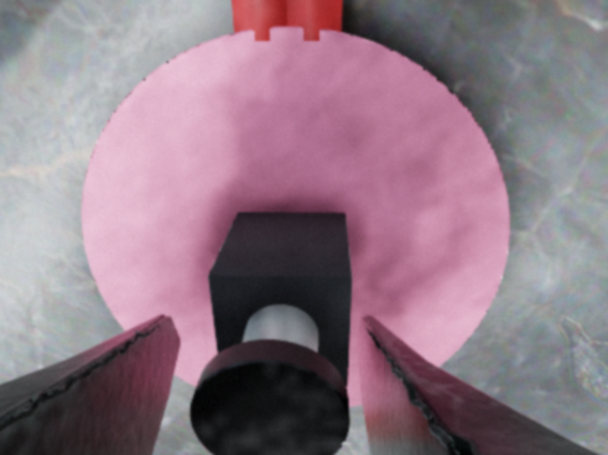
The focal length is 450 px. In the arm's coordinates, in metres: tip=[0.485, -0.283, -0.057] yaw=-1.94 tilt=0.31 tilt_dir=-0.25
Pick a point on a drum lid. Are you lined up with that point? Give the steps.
Drum lid: pixel (258, 170)
Going straight down, the gripper lands at: (267, 288)
Offset right in the image ≈ 0.000 m
Offset up in the image ≈ 0.031 m
Image right, in the arm's axes = (cos(yaw), sin(yaw)) = (cos(-1.94), sin(-1.94)) = (-0.361, -0.933)
Image up, in the arm's axes = (-sin(yaw), cos(yaw)) = (0.933, -0.361)
Move = offset right * image right + offset up * image up = 0.000 * (-0.361, -0.933) + 0.031 * (0.933, -0.361) = (0.029, -0.011) m
Target = tip + move = (0.485, -0.283) + (0.029, -0.011) = (0.514, -0.294) m
Distance to move = sqrt(0.029^2 + (-0.011)^2) = 0.031 m
Lined up (within 0.02 m)? 0.031 >= 0.02, so no
